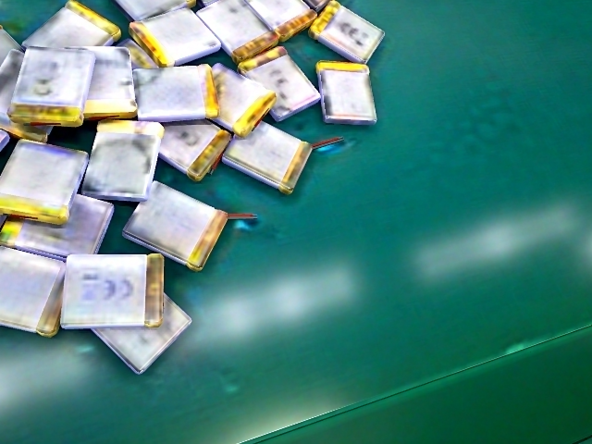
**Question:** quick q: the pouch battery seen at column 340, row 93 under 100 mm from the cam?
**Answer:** Nope.

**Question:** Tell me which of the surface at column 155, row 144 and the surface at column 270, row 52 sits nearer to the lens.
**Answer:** surface at column 155, row 144

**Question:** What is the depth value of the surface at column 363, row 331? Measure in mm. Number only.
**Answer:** 154

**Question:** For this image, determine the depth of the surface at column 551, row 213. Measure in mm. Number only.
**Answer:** 188

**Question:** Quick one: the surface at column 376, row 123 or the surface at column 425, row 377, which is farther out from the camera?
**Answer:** surface at column 376, row 123

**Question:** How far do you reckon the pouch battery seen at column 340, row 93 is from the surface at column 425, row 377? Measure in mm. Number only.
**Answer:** 100

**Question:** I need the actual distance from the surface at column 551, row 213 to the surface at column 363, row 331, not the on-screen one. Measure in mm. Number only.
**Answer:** 90

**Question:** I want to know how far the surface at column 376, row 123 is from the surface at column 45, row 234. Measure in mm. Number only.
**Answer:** 115

